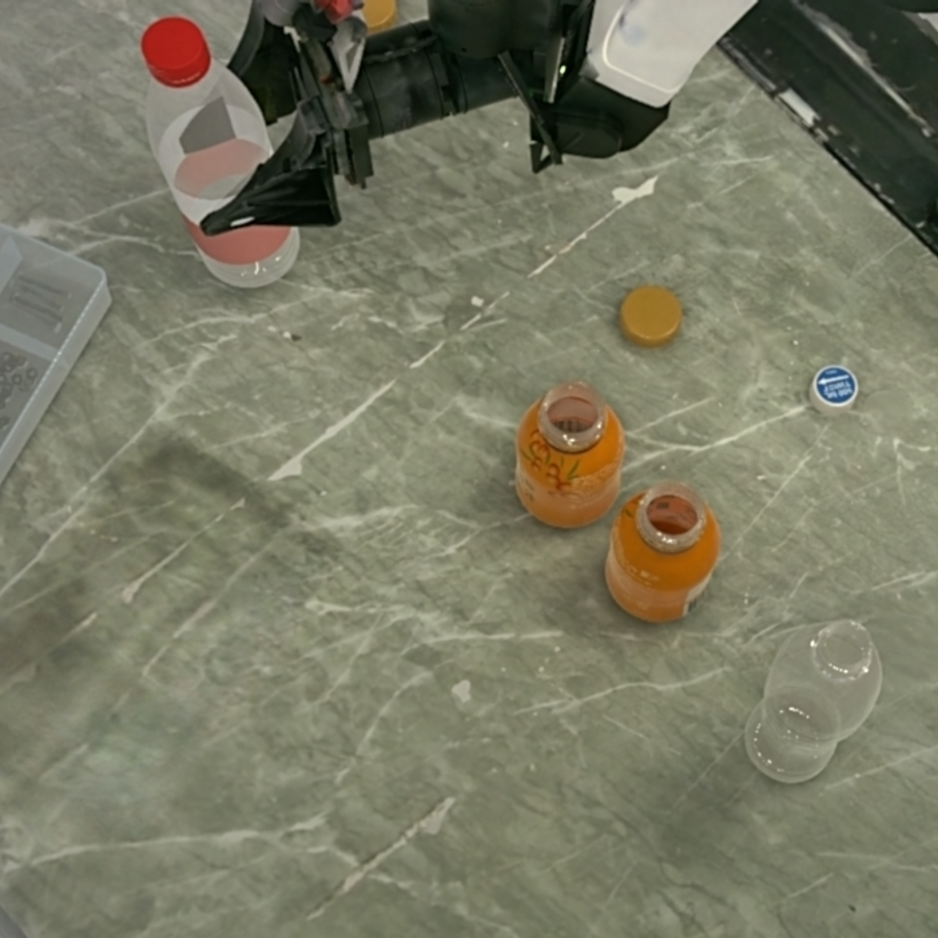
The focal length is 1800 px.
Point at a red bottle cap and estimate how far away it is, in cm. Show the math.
Location: (162, 48)
Opposite edges: (164, 17), (185, 79)
Size in the image = sqrt((185 - 164)^2 + (79 - 17)^2) = 65 px
Real size: about 3.5 cm
Distance from the camera = focal length * real size / size in the image = 1800 * 3.5 / 65 = 96.9 cm
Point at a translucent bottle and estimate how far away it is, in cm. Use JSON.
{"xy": [205, 131], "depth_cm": 97.6}
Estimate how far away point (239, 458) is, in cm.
111.6
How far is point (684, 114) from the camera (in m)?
1.235
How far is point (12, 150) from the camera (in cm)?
117.1
